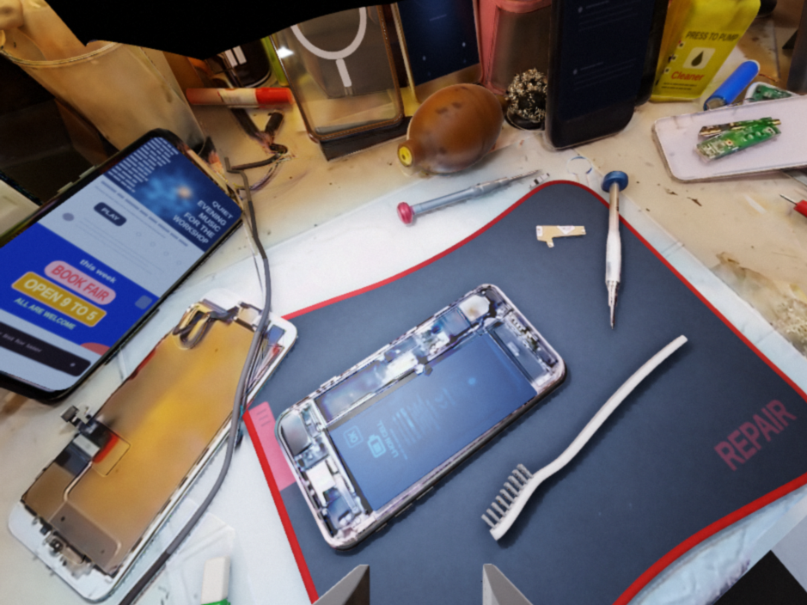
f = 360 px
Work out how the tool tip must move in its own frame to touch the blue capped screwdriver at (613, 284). Right: 11.5 cm, then up: 8.6 cm, then forward: 14.1 cm.
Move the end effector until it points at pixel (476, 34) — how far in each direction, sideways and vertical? Right: 3.5 cm, then up: 30.1 cm.
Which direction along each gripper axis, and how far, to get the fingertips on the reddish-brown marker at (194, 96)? Left: 20.9 cm, then up: 25.2 cm, then forward: 22.3 cm.
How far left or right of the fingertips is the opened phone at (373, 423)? Left: 3.3 cm.
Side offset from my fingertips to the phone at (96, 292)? Left: 19.8 cm.
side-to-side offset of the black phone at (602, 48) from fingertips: Right: 12.0 cm.
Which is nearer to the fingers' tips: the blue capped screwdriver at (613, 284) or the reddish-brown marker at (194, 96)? The blue capped screwdriver.
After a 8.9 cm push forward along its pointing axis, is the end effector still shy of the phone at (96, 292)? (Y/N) Y.
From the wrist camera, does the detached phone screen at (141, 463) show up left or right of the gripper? Left.
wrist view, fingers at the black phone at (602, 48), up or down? Up.
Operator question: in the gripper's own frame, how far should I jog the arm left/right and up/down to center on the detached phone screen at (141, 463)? Left: 15.5 cm, then down: 1.1 cm.
